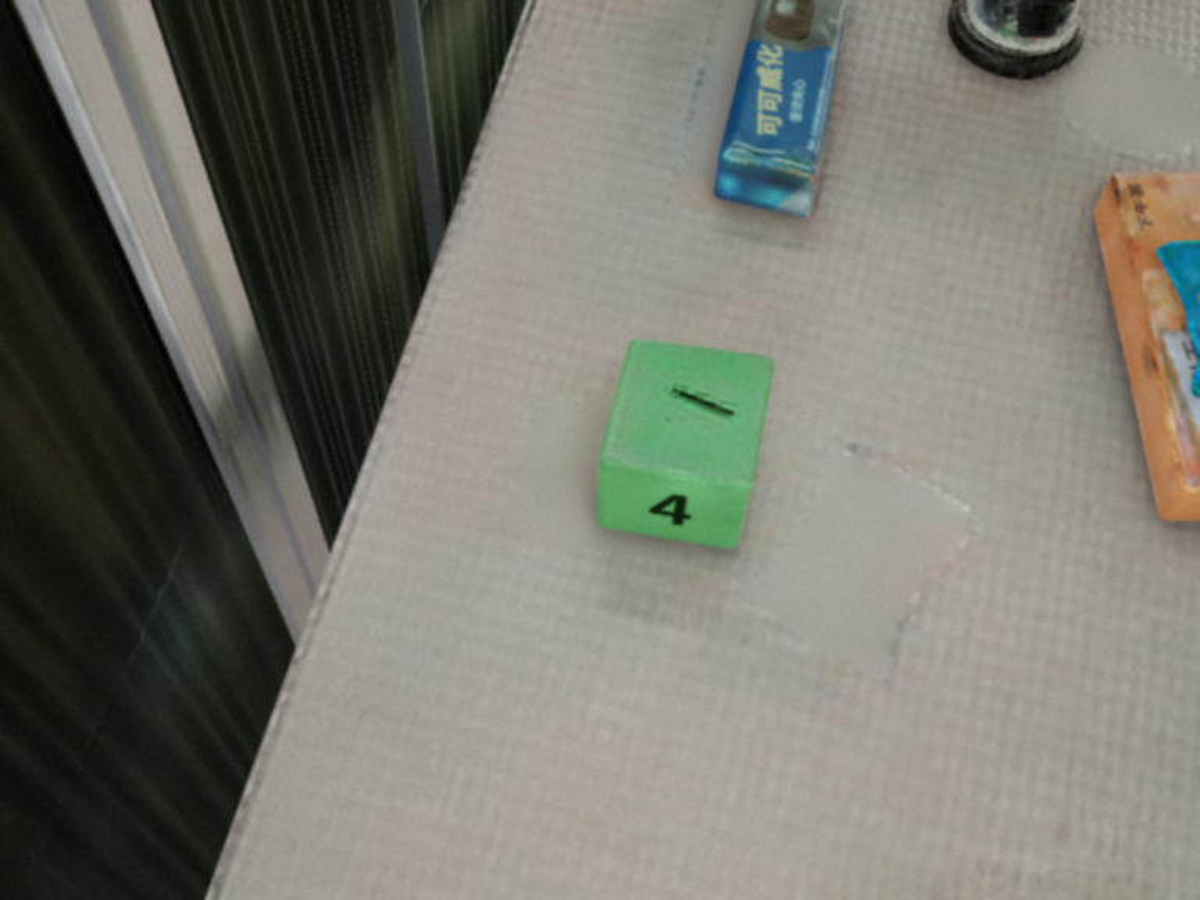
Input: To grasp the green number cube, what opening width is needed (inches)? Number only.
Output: 2.8
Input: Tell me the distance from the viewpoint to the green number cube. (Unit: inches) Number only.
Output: 27.0
